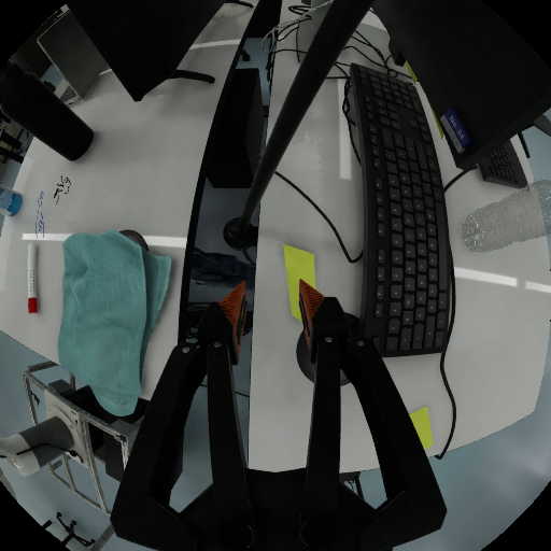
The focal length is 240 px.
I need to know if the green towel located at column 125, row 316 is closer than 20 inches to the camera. yes
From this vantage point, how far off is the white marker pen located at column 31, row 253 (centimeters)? 27.5 centimeters
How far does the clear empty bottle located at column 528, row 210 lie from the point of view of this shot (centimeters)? 13.5 centimeters
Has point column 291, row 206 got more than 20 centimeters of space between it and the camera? yes
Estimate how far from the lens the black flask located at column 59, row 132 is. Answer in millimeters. 225 millimeters
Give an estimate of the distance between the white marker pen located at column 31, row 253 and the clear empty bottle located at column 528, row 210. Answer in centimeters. 73.4 centimeters
